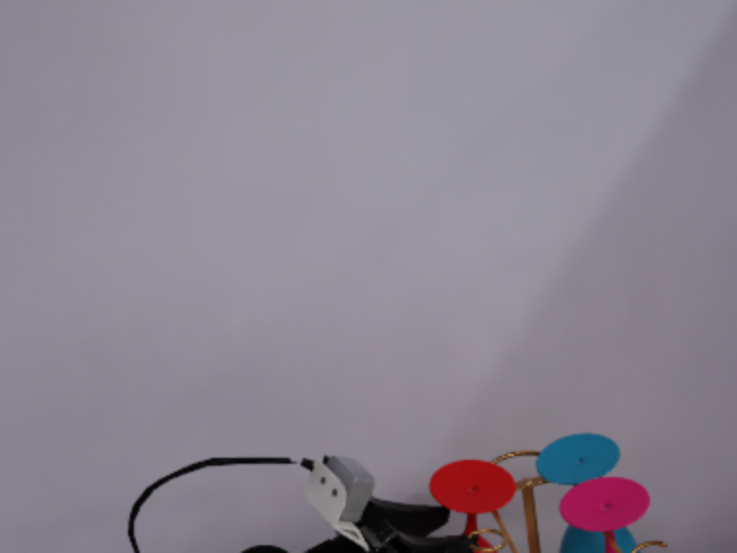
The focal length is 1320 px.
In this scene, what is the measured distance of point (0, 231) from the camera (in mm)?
1263

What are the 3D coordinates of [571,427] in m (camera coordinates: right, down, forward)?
(0.230, 0.172, 1.494)

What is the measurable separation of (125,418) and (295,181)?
0.298 meters

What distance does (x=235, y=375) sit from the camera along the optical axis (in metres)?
1.372

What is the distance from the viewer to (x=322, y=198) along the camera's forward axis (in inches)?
52.33

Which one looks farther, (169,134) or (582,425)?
(582,425)

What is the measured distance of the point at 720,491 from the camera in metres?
1.576

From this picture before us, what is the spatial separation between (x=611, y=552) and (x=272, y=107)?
52.5 centimetres

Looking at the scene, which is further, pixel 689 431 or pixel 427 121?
pixel 689 431

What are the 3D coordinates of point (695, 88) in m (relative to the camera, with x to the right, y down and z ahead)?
(0.348, -0.200, 1.386)

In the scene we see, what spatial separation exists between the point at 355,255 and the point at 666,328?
14.90 inches

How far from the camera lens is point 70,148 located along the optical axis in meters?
1.252

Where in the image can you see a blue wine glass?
[582,466]

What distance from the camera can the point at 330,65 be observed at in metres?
1.284

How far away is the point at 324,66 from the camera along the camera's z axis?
1283mm

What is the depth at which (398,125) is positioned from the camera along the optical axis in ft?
4.336

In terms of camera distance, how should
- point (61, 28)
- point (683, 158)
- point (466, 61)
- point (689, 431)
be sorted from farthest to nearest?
point (689, 431) → point (683, 158) → point (466, 61) → point (61, 28)

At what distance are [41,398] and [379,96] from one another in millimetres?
448
